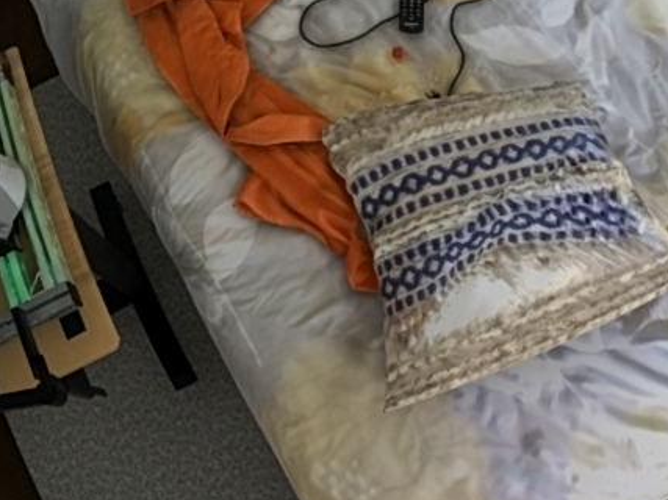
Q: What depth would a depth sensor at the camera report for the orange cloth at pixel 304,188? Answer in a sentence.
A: It's roughly 1.216 m from the lens.
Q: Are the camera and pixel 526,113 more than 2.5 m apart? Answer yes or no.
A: no
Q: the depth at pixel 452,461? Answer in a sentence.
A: I'd say 1.114 m.
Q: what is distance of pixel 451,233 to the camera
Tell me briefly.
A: 1.083 m or so.
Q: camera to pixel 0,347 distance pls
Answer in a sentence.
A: I'd estimate 1.169 m.
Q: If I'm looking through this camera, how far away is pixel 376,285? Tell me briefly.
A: Somewhere near 1.193 m.
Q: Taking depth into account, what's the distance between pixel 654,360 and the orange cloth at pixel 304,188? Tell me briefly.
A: Just about 0.670 m.
